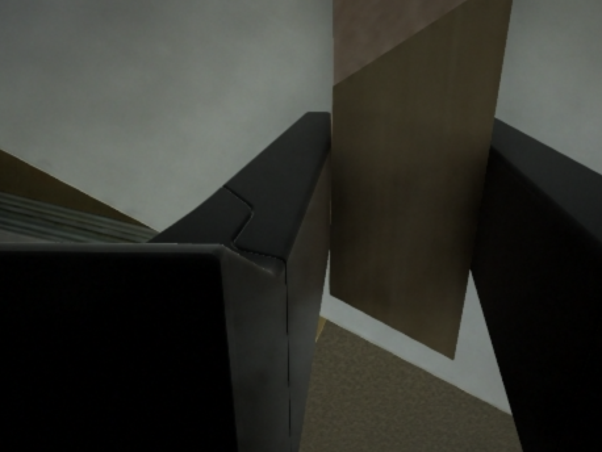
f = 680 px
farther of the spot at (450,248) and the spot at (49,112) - The spot at (49,112).
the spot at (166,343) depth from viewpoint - 4.2 cm.
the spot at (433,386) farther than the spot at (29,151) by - 160.2 cm.
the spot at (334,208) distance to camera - 9.7 cm.
